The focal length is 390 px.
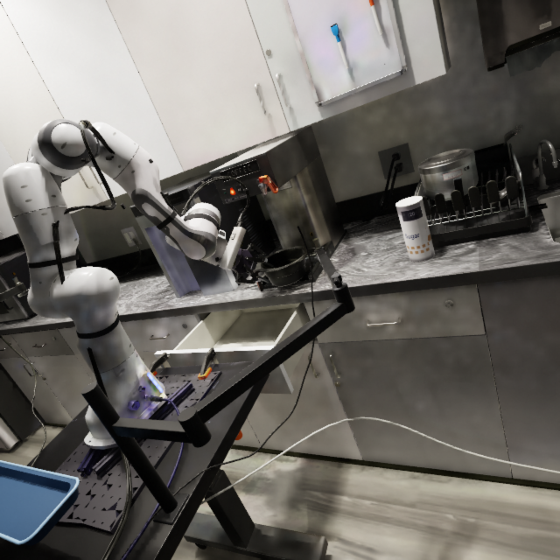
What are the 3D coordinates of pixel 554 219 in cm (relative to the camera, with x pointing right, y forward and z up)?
(90.6, 128.7, 20.1)

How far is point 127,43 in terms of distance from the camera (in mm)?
1386

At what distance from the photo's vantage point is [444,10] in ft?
4.13

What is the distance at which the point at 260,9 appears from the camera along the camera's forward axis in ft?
3.83

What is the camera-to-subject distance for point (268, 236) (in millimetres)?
1734

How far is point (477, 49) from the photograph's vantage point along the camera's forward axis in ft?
4.18

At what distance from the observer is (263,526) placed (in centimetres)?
137.4

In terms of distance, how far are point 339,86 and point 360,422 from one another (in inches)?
45.70

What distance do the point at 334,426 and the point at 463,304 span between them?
2.439ft

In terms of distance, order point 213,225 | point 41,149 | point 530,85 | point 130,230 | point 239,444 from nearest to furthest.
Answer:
point 41,149 < point 213,225 < point 530,85 < point 239,444 < point 130,230

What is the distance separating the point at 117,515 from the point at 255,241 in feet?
3.62

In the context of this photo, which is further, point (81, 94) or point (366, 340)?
point (81, 94)

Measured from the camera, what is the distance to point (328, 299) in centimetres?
122.5

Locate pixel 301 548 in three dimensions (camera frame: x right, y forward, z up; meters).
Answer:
(0.070, 1.263, -0.870)

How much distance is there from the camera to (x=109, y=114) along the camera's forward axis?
156.6 centimetres

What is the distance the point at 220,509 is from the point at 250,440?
1.860 ft
